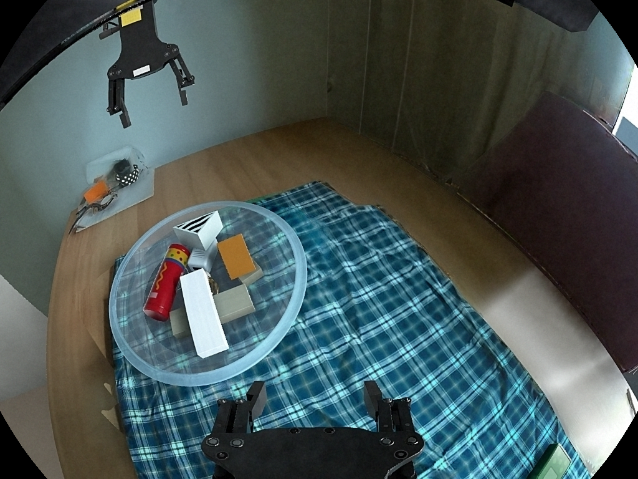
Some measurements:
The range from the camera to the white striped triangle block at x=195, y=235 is 249 mm.
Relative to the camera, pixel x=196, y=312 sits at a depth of 207 mm.
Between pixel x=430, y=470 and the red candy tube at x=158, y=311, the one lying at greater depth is the red candy tube at x=158, y=311.
